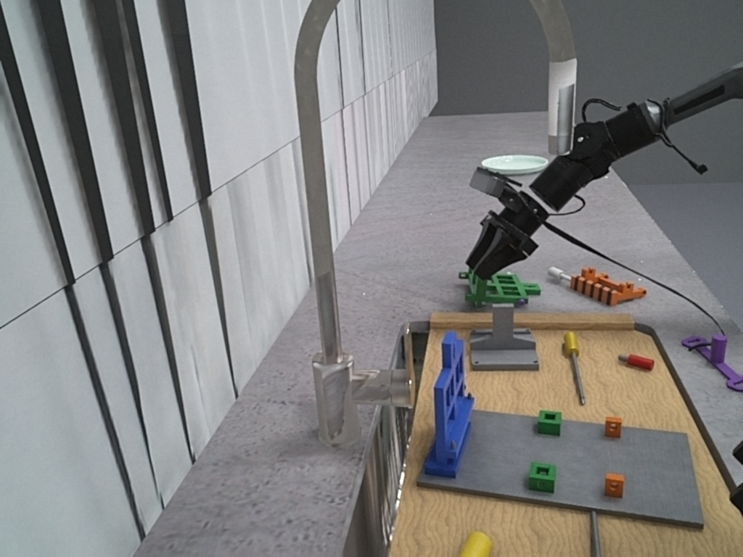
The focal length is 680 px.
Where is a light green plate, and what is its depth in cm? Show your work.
Pixel: (494, 162)
Edges: (481, 164), (546, 164)
Span in the image = 546 − 481 = 65 px
Physical span ≈ 19.1 cm
Depth = focal length × physical span / span in the image = 680 × 19.1 / 65 = 199.8 cm
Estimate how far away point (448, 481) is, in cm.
67.8
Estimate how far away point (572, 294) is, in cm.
109.9
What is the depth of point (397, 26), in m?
2.357
